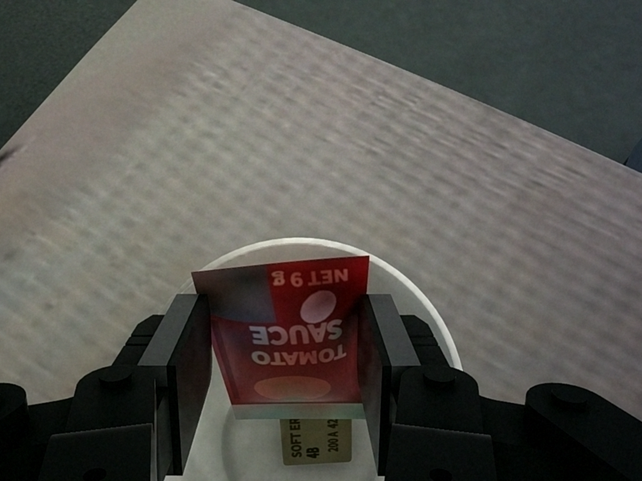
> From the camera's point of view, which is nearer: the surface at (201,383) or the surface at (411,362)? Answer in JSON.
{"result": "surface at (411,362)"}
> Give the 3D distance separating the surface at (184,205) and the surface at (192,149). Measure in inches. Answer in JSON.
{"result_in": 1.2}
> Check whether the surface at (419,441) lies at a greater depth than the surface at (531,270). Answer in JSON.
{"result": false}
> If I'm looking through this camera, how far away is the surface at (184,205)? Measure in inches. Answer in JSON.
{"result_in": 11.1}
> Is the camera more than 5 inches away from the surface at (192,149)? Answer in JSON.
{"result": true}
